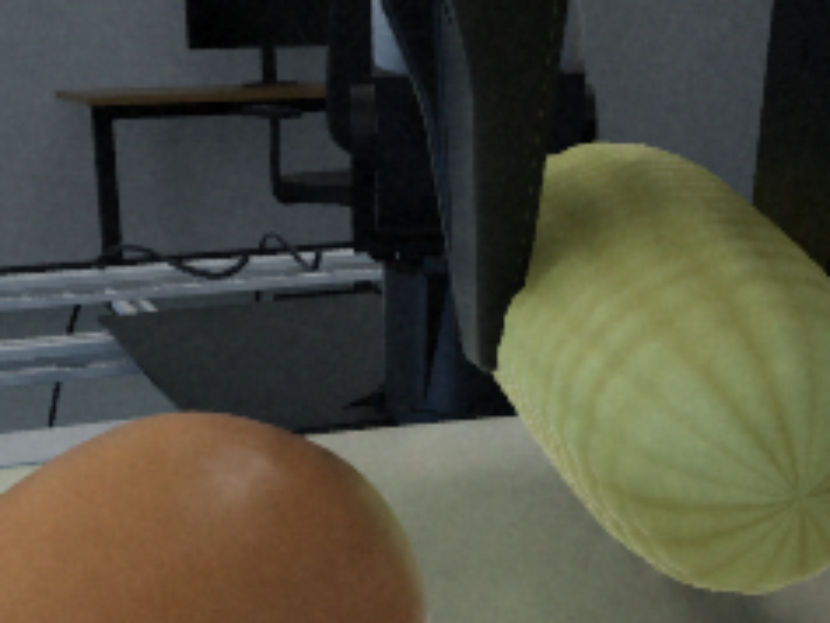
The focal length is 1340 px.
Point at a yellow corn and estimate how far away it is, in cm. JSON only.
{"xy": [663, 281], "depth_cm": 11.4}
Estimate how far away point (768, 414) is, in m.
0.10
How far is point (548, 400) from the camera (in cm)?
12.1
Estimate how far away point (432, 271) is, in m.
0.47
